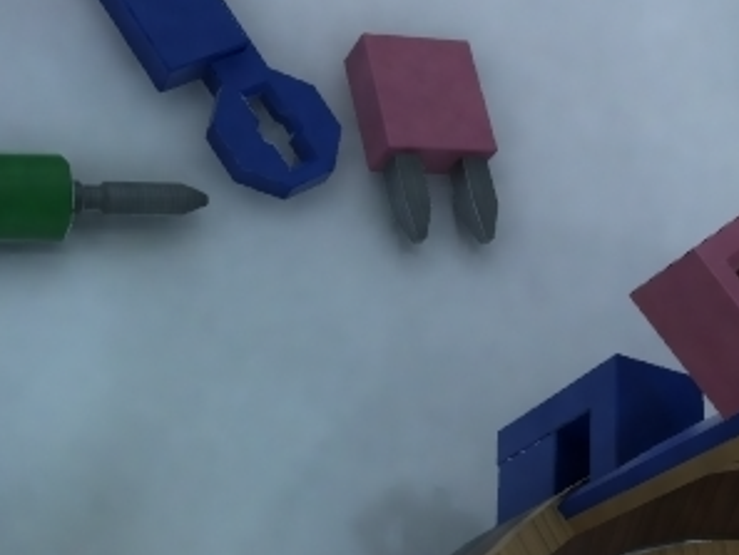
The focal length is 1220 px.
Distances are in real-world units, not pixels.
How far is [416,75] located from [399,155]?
0.022 meters

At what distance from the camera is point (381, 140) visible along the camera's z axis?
29.0 cm

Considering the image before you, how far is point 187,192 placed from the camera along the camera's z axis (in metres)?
0.258

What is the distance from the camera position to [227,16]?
0.944 feet

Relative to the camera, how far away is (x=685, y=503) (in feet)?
0.700

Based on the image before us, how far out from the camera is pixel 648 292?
0.519ft

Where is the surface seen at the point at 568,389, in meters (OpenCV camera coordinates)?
(0.032, 0.018, 0.203)

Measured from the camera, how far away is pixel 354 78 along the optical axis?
30.2 cm

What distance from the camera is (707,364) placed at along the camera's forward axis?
0.513ft

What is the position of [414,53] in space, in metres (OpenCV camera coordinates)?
(0.010, -0.053, 0.303)

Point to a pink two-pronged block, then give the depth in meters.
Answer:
(414, 83), 0.299 meters

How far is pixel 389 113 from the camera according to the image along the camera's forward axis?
0.291 m
